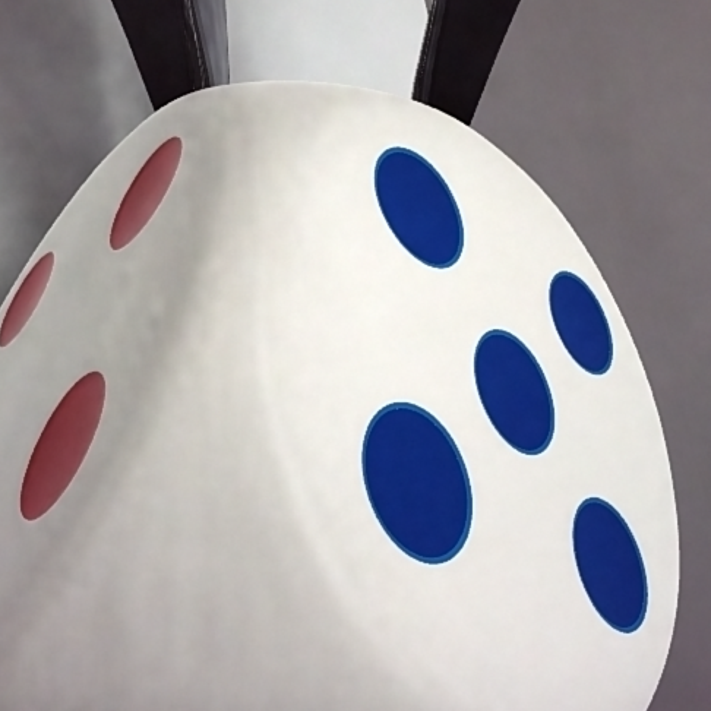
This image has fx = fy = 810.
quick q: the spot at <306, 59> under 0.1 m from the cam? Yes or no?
No.
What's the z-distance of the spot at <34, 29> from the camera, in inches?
Roughly 7.1 in.
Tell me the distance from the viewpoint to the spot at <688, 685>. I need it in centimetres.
It's roughly 56.9 cm from the lens.
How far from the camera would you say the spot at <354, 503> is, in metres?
0.071 m from the camera.
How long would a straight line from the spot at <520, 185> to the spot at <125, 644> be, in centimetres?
Looks like 7.9 cm.
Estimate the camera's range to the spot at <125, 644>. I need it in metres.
Close to 0.068 m.
